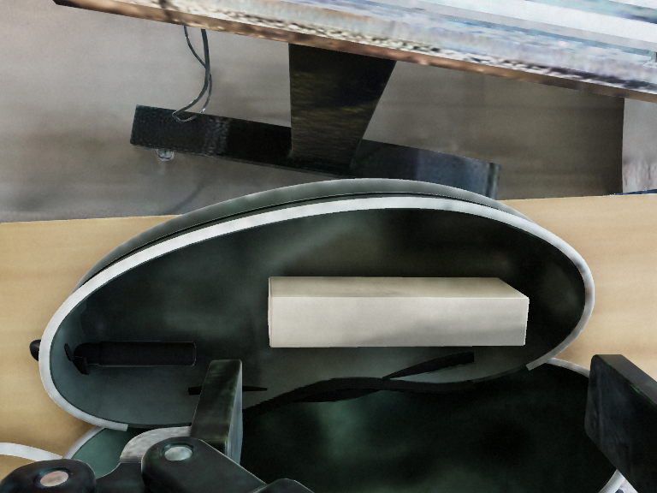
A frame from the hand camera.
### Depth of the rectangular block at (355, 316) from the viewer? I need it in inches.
7.1 inches from the camera.

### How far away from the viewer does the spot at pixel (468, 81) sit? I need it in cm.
It's roughly 118.3 centimetres from the lens.

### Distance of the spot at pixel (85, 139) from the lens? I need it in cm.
Its depth is about 113.9 centimetres.

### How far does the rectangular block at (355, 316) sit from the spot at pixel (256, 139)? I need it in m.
~0.888 metres

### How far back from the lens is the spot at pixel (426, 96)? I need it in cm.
I'd say 117.7 centimetres.

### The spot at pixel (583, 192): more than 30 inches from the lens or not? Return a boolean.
true

